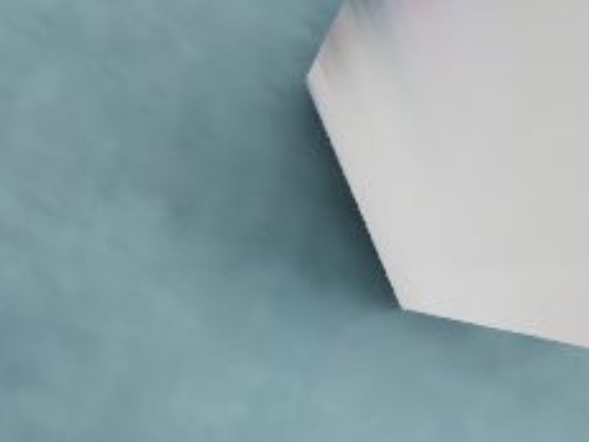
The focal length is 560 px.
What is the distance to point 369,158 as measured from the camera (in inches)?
4.72

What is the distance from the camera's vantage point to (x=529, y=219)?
0.075 m

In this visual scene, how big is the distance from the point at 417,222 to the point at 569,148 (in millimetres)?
46

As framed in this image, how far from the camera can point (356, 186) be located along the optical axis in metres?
0.135

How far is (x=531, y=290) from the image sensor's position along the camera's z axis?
3.15 inches

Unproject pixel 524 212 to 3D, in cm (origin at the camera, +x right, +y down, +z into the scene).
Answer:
(2.8, 0.0, 7.5)

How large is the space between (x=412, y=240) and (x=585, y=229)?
0.164 ft

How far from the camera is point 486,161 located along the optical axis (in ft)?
0.259

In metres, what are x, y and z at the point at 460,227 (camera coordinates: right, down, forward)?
(0.026, 0.002, 0.093)

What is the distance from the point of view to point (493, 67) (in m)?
0.071

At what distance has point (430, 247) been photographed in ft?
0.353

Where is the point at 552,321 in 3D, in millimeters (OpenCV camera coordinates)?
(34, 14, 78)

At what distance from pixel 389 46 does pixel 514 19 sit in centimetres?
3.0

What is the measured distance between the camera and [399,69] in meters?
0.093

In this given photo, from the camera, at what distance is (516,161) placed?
0.073 m
